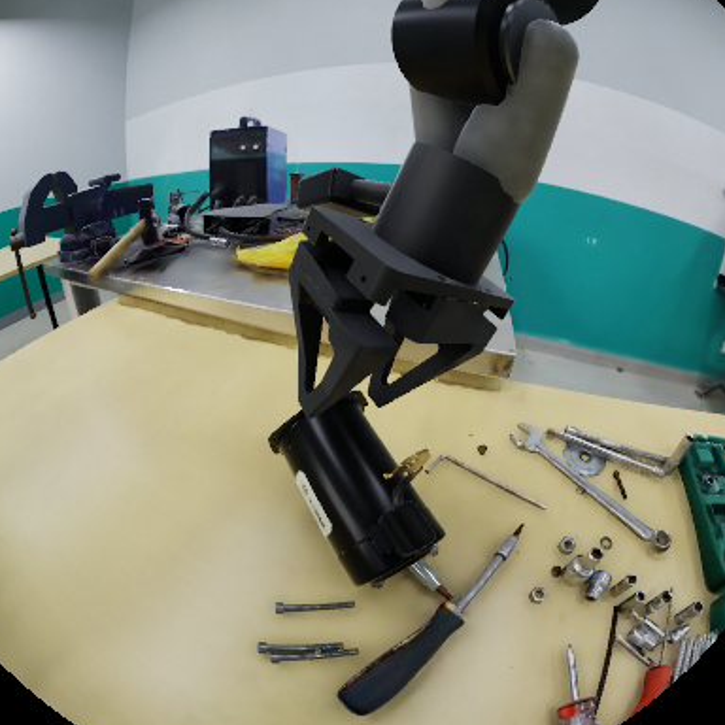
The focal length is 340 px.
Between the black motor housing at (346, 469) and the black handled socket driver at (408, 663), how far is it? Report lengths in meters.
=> approx 0.123m
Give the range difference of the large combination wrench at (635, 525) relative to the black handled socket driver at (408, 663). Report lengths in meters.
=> Close to 0.073m.
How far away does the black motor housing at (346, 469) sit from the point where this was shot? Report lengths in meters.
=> 0.184m or so.
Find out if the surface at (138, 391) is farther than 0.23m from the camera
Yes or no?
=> Yes.
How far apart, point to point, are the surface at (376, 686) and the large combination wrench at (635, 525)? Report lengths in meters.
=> Approximately 0.244m.
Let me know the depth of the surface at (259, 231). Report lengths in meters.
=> I'd estimate 0.747m.
